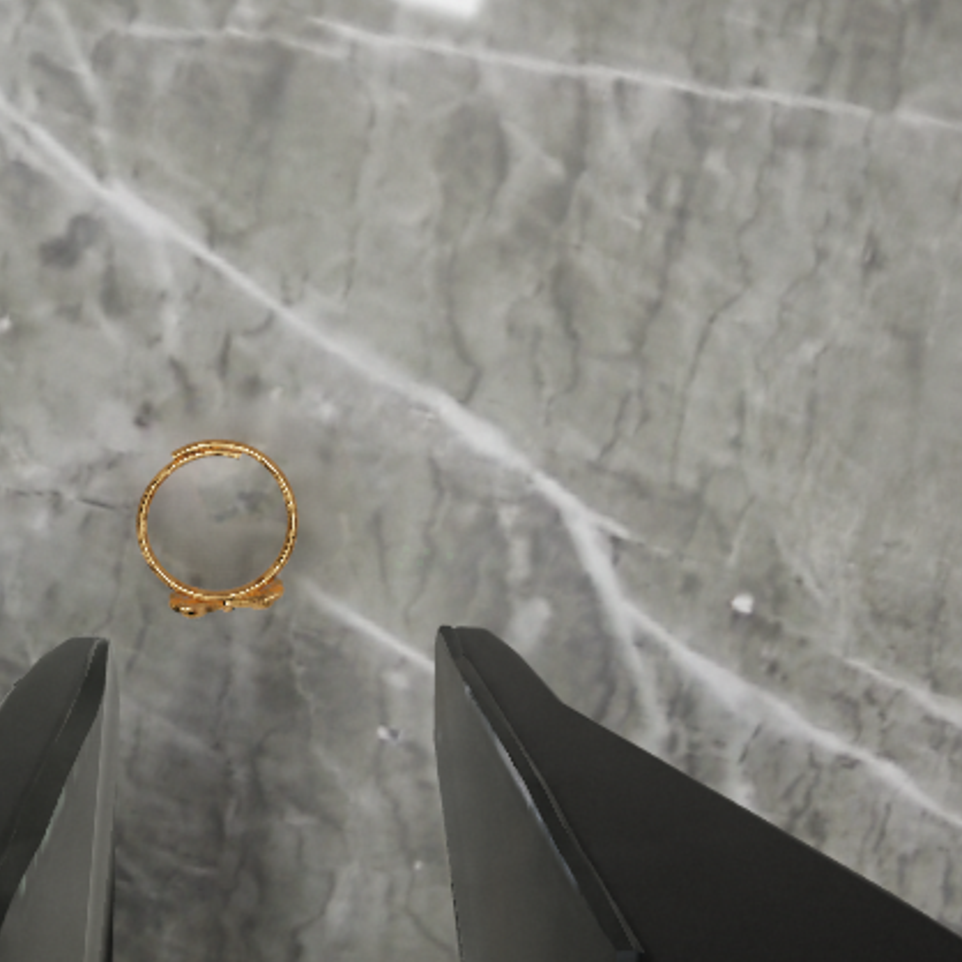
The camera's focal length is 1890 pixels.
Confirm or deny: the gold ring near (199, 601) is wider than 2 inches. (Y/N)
N.
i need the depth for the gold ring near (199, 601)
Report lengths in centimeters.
The depth is 24.5 centimeters.
